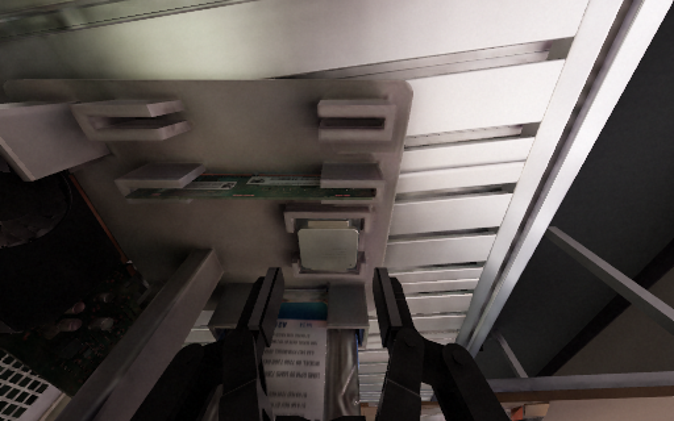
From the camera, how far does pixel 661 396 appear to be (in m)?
0.588

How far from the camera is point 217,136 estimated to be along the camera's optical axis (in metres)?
0.123

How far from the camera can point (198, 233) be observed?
0.164 metres

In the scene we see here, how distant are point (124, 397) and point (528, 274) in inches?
77.72

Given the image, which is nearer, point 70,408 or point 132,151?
point 70,408

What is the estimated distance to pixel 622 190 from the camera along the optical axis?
1075 millimetres

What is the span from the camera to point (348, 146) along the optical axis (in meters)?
0.126

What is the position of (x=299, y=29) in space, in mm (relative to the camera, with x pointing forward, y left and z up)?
(103, 18, 89)

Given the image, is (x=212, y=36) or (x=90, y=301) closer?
(x=212, y=36)

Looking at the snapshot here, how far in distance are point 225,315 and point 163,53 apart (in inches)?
7.01

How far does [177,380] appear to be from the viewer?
0.079 metres

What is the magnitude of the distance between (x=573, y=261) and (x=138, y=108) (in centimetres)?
209.5

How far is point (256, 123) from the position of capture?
119 mm

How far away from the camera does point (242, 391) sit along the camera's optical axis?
0.239 ft

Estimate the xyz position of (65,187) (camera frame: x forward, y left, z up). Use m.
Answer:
(0.118, 0.153, 0.013)

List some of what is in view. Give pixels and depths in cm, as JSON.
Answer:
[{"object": "green ram stick", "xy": [209, 183], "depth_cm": 12.3}, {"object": "silver cpu", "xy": [323, 247], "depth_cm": 15.1}]

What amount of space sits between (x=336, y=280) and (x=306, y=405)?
88 millimetres

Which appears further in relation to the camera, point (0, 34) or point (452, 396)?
point (0, 34)
